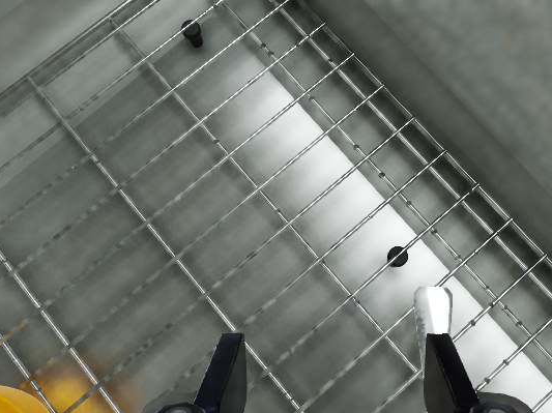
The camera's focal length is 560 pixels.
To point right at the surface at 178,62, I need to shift 0.098 metres to the left and 0.085 metres up.
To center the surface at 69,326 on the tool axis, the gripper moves 0.156 metres to the left and 0.067 metres down.
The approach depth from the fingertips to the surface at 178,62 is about 0.219 metres.
